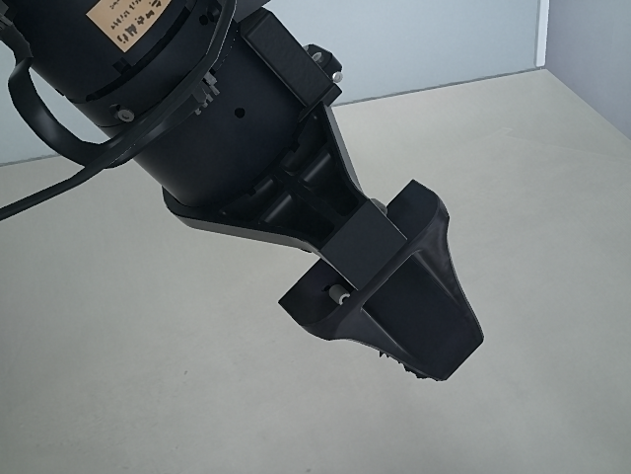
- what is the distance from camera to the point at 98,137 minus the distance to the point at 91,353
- 258 millimeters
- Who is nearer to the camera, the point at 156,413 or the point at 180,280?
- the point at 156,413
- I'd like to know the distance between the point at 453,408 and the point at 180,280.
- 240 millimeters
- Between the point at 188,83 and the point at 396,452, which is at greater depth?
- the point at 396,452
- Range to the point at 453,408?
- 652 millimeters
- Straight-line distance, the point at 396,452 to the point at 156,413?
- 156 millimeters
